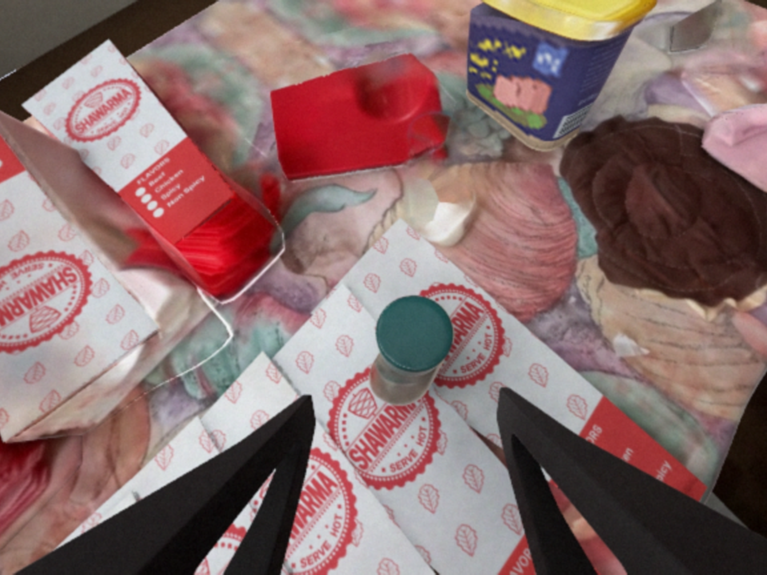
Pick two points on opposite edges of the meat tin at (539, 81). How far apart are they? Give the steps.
True size ≈ 11.3 cm
Opposite edges: (466, 69), (600, 92)
Size in pixels = √((600 − 466)² + (92 − 69)²) = 136 px
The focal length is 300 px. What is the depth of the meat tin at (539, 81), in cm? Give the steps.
Distance from the camera = focal length × true size ÷ size in pixels = 300 × 11.3 ÷ 136 = 24.9 cm
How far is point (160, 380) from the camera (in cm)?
22.9
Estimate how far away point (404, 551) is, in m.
0.18
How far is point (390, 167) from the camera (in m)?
0.29
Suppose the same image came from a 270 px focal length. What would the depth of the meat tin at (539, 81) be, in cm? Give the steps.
Distance from the camera = focal length × true size ÷ size in pixels = 270 × 11.3 ÷ 136 = 22.4 cm
